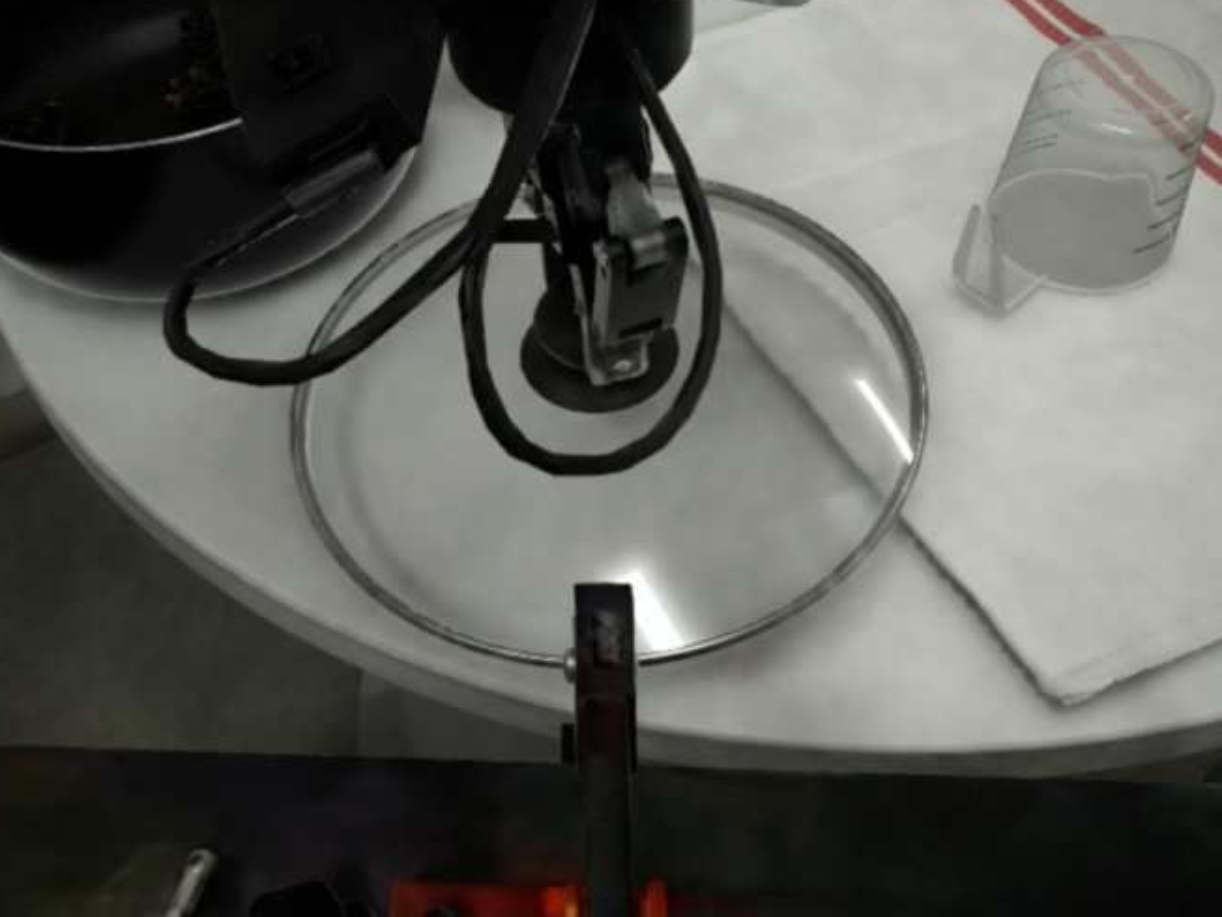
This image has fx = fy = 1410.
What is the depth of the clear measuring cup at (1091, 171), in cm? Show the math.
Physical size ≈ 10.9 cm
Opposite edges: (1051, 286), (1139, 37)
Apparent size = √((1139 − 1051)² + (286 − 37)²) = 264 px
Distance = focal length × physical size ÷ apparent size = 1410 × 10.9 ÷ 264 = 58.2 cm
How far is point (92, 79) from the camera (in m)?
0.764
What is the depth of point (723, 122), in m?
0.704
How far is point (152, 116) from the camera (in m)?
0.742
